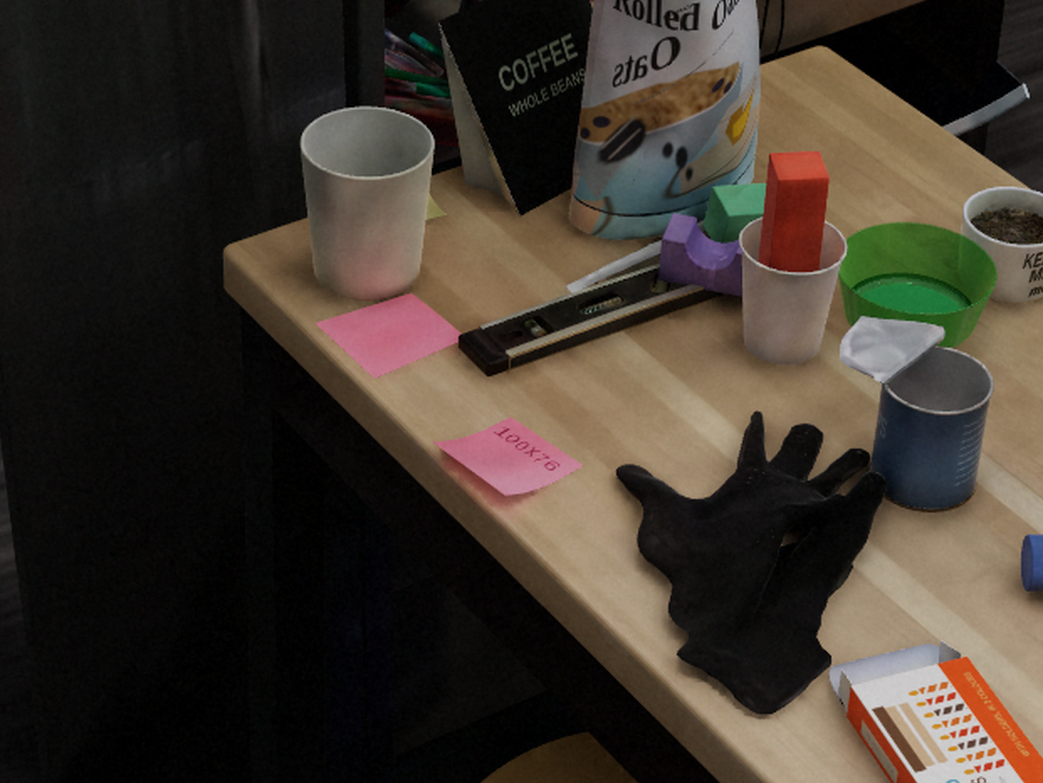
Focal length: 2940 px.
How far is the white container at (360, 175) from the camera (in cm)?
220.9
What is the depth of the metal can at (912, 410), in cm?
200.7
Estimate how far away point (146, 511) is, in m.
2.69
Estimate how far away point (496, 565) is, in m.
2.04
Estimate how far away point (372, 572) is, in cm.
297.1
